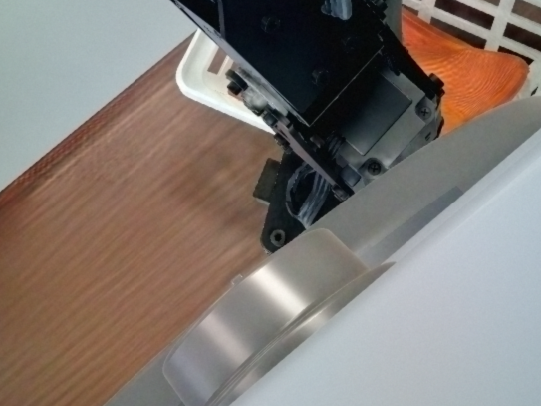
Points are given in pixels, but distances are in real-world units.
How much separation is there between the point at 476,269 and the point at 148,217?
50.4 cm

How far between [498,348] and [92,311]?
0.50 m

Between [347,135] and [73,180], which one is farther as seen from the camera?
[73,180]

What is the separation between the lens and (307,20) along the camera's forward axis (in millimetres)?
480

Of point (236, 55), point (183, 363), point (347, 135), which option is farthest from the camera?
point (347, 135)

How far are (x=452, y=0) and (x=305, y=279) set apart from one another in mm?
492

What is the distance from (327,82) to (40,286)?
298mm

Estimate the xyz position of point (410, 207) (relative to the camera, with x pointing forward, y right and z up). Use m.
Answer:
(0.420, 0.032, -0.001)

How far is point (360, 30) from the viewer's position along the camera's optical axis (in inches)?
19.45

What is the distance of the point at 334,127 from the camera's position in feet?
1.73

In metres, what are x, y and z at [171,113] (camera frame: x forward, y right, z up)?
(0.773, -0.042, 0.038)

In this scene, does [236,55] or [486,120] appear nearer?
[486,120]

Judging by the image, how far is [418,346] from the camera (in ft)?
0.86

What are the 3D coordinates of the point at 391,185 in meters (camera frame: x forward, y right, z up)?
(0.429, 0.028, 0.004)

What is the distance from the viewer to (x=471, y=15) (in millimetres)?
778

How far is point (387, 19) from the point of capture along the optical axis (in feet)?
2.01

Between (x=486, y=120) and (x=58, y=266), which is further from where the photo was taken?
(x=58, y=266)

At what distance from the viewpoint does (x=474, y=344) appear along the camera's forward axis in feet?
0.86

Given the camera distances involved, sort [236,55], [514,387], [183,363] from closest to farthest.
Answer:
[514,387] < [183,363] < [236,55]

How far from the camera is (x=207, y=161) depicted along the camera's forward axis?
768mm

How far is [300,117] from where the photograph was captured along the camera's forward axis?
0.50 meters

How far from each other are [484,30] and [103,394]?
21.7 centimetres
